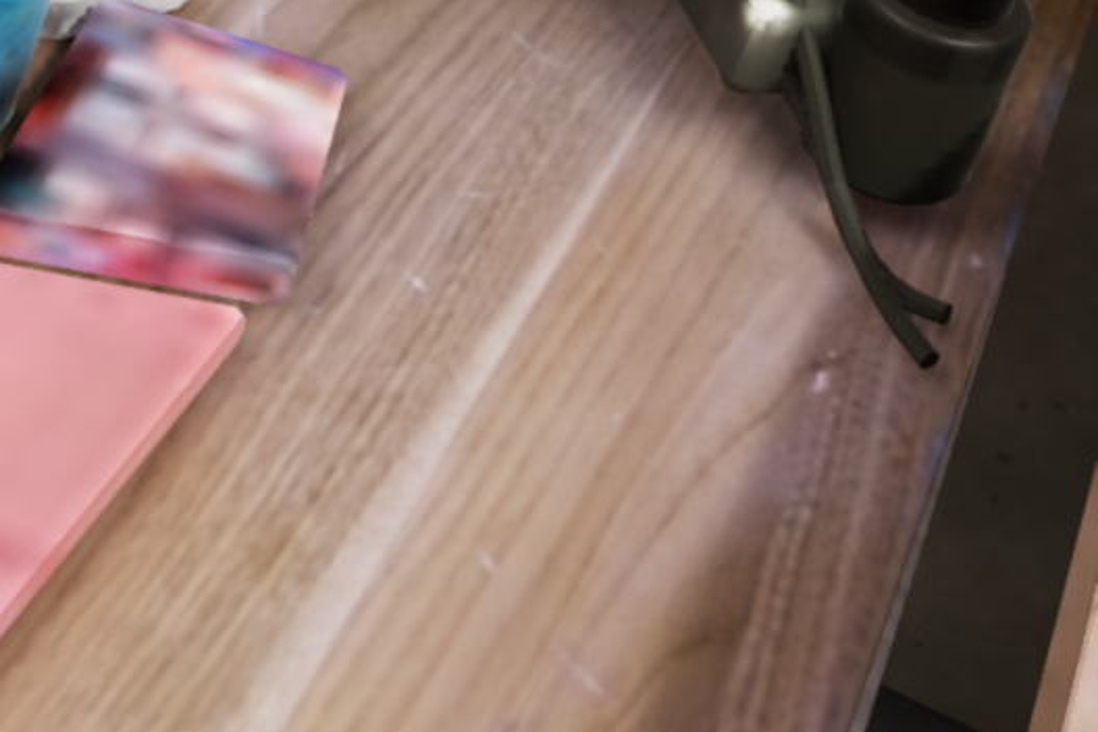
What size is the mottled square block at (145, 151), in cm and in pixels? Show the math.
Physical span ≈ 7.4 cm
Endpoints: (25, 118), (316, 198)
Span in pixels = √((316 - 25)² + (198 - 118)²) = 302 px
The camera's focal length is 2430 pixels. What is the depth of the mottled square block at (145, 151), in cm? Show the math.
Depth = focal length × physical span / span in pixels = 2430 × 7.4 / 302 = 59.5 cm
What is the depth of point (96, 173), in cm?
58.8
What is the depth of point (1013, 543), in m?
1.413
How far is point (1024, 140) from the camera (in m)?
0.716
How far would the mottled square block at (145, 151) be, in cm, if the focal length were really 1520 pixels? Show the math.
Depth = focal length × physical span / span in pixels = 1520 × 7.4 / 302 = 37.2 cm
